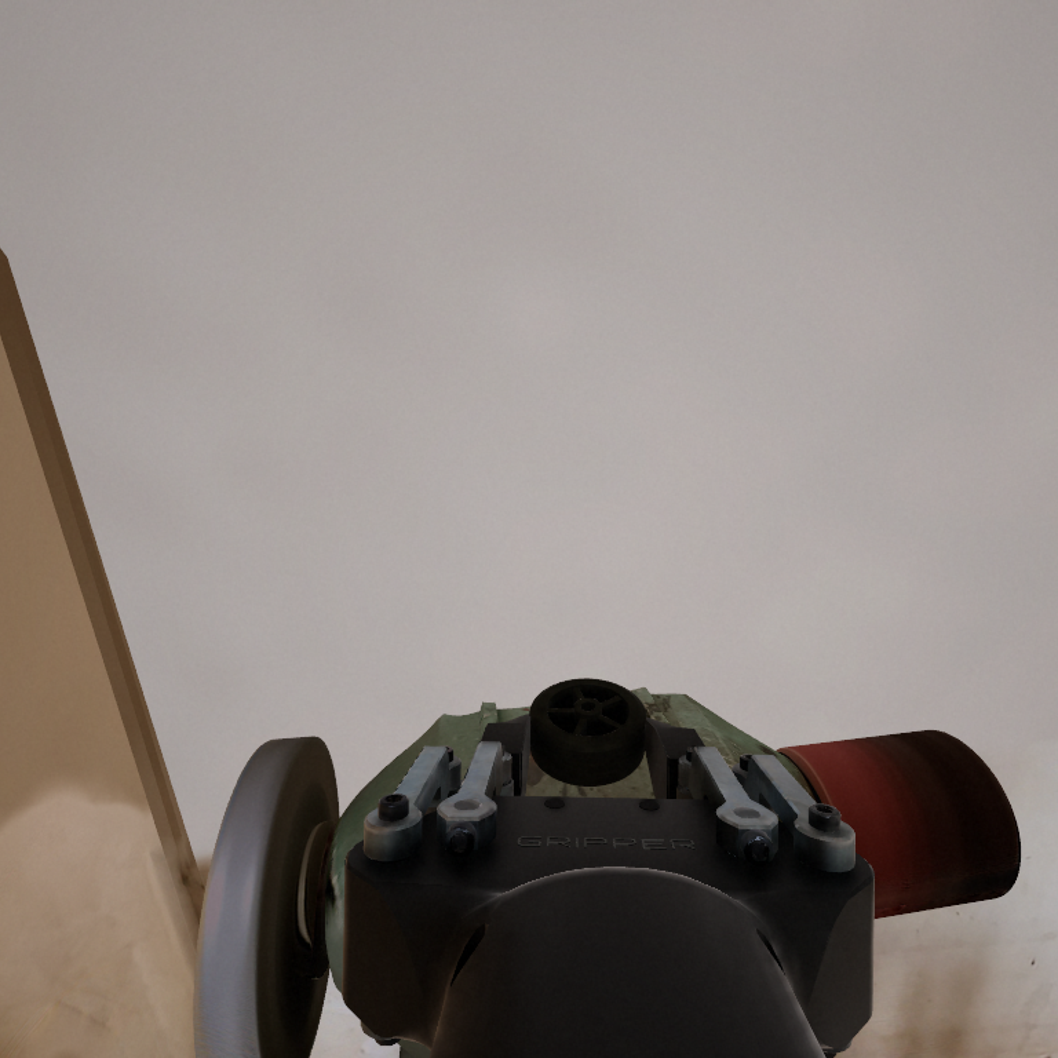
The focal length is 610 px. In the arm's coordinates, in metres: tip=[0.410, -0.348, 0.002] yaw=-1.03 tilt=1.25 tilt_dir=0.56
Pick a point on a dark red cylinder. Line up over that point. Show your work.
Dark red cylinder: at (908, 806)
Spot straight below the gripper: (590, 813)
Offset right in the image ≈ 0.144 m
Offset up in the image ≈ 0.035 m
Image right, in the arm's axes = (cos(yaw), sin(yaw)) = (cos(-1.03), sin(-1.03)) = (0.515, -0.857)
Image up, in the arm's axes = (-sin(yaw), cos(yaw)) = (0.857, 0.515)
Move = offset right × image right + offset up × image up = 0.144 × (0.515, -0.857) + 0.035 × (0.857, 0.515) = (0.104, -0.105) m
Goal = tip + move = (0.410, -0.348) + (0.104, -0.105) = (0.514, -0.453) m
Distance to move = √(0.104² + (-0.105)²) = 0.148 m
Already lined up (within 0.02 m)? 0.148 ≥ 0.02, so no
